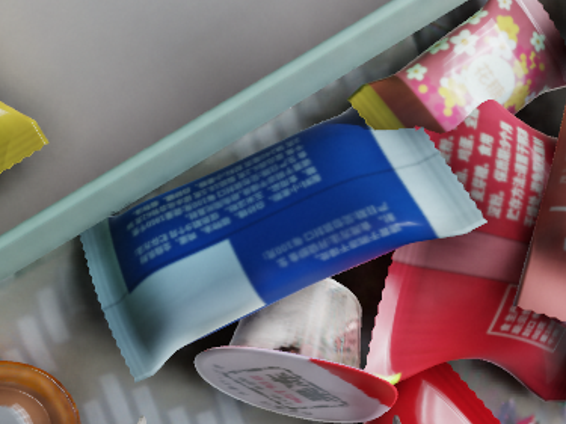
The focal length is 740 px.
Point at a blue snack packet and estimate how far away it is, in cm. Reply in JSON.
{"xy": [165, 254], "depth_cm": 16.6}
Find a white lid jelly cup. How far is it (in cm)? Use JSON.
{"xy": [283, 349], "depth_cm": 15.8}
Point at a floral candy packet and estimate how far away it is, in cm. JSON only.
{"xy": [503, 30], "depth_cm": 17.5}
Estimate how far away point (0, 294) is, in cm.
18.6
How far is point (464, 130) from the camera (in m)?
0.174
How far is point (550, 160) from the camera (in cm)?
16.9
